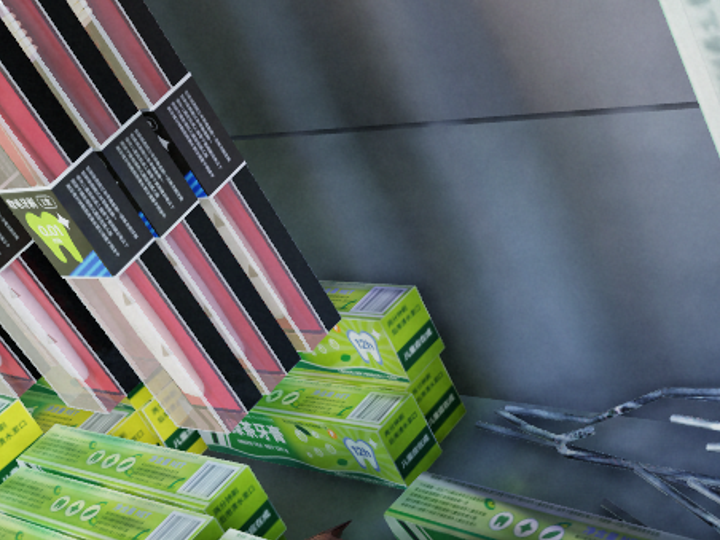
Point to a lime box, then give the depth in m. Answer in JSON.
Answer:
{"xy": [172, 534], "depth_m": 0.616}

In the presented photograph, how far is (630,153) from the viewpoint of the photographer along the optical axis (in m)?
0.57

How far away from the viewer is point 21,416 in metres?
0.78

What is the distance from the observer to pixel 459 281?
0.71 m

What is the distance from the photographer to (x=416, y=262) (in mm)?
725

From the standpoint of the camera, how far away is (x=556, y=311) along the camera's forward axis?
673 mm

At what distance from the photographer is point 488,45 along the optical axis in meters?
0.59

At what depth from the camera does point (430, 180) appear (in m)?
0.67

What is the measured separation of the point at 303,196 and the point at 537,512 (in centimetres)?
25.6

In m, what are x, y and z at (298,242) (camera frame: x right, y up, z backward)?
(-0.037, 0.016, -0.789)

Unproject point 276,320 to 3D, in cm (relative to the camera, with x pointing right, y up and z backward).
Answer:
(-3.6, -2.3, -57.0)

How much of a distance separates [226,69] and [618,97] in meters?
0.25

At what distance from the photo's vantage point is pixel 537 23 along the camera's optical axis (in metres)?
0.56
